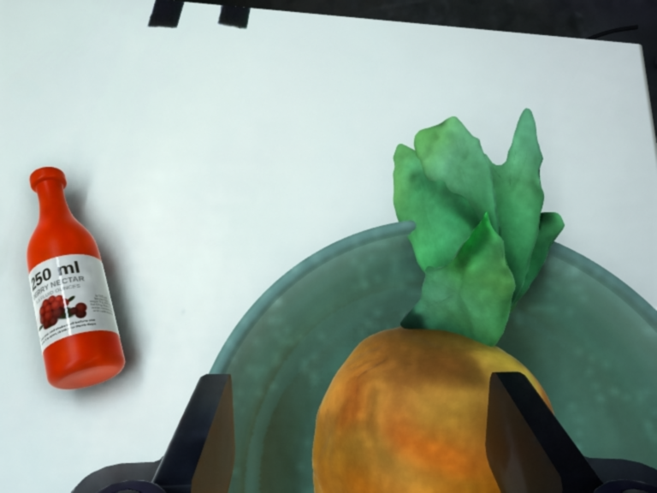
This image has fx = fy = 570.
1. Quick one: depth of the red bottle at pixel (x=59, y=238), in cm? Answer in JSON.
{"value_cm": 26}
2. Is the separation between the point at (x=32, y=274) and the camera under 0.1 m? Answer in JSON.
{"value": false}
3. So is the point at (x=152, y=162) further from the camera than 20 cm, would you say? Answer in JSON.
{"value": true}
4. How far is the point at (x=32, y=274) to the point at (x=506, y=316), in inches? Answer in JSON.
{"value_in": 8}
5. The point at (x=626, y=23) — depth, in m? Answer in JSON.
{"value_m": 1.40}
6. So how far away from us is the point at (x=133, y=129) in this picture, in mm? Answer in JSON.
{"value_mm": 321}
